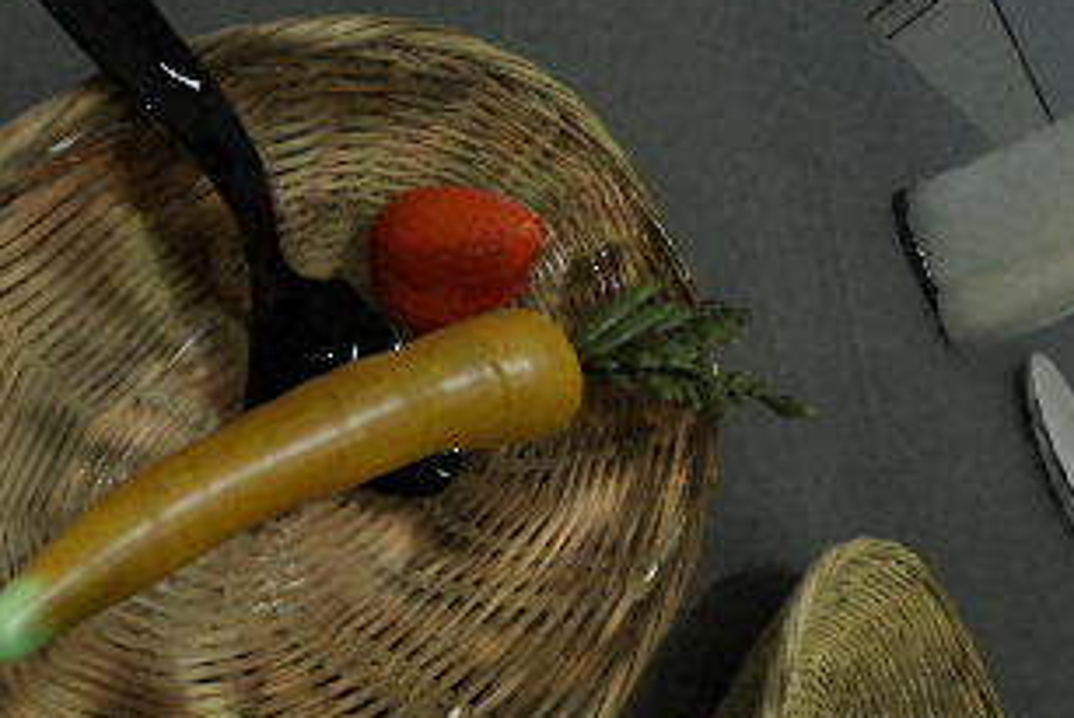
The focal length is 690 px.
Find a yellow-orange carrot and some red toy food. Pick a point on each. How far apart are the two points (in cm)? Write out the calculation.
Yellow-orange carrot: pixel (449, 387), depth: about 16.1 cm
Red toy food: pixel (456, 236), depth: about 18.0 cm
Difference in the image plane: about 3.8 cm
Depth difference = 18.0 - 16.1 = 1.9 cm
Total distance = sqrt(difference in the image plane^2 + depth difference^2) = sqrt(3.8^2 + 1.9^2) = 4.2 cm
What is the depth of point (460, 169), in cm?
21.6
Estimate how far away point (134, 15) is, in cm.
11.7
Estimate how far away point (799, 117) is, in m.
0.561
